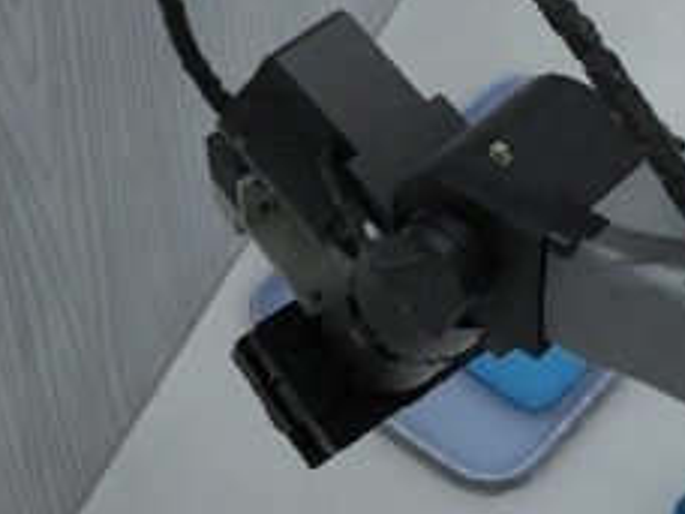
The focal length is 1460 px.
Q: Depth reading at the spot at (340, 157)?
A: 20.6 inches
Q: Which of these is closer to the viewer: the spot at (665, 365) or the spot at (295, 46)?
A: The spot at (665, 365)
Q: what is the distance from camera to the spot at (524, 49) minus the distance to the spot at (473, 368)
A: 7.8 inches
Q: Find the distance between the spot at (512, 184) and the camera.
A: 17.8 inches
Q: So how far is the spot at (596, 362) from the spot at (524, 49)?
A: 27.8 inches
Q: does the spot at (596, 362) sit further than 10 inches away from the lens
True or false?
A: True
